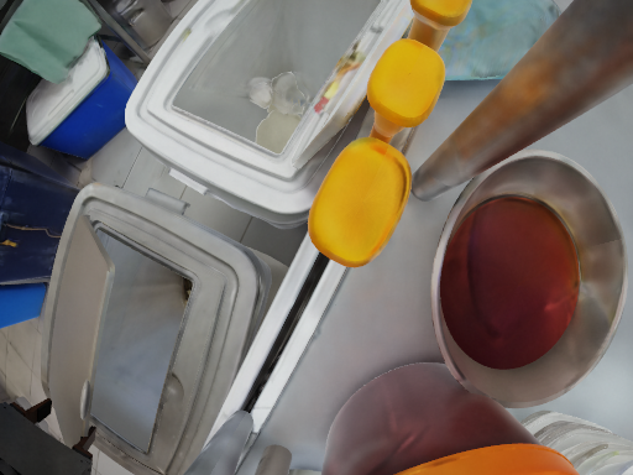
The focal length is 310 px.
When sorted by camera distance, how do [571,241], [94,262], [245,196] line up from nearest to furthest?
1. [571,241]
2. [94,262]
3. [245,196]

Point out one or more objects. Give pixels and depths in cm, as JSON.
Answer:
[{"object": "crumpled scrap", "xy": [261, 92], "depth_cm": 68.4}, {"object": "yellow-orange handled utensil", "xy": [406, 68], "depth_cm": 9.4}, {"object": "metal bowl", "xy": [527, 248], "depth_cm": 17.7}]

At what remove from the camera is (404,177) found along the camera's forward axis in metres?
0.095

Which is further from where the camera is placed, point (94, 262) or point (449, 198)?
point (94, 262)

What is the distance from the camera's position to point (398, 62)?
0.310 ft

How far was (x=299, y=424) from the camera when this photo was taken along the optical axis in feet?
0.712

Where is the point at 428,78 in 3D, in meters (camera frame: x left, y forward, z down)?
(-0.039, 0.094, -0.055)

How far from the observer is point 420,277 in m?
0.218

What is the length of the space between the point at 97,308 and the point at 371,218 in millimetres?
316

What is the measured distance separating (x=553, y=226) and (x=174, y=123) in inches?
18.71

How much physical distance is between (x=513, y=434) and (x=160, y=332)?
85.3 centimetres

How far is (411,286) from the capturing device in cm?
21.8

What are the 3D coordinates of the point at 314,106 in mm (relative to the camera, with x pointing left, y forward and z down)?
(3, 406, -181)

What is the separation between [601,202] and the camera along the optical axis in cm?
14.4

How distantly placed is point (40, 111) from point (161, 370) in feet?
3.658

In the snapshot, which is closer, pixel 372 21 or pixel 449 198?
pixel 449 198

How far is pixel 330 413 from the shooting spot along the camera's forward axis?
21.6cm

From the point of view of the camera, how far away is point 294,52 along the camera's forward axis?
64.5cm
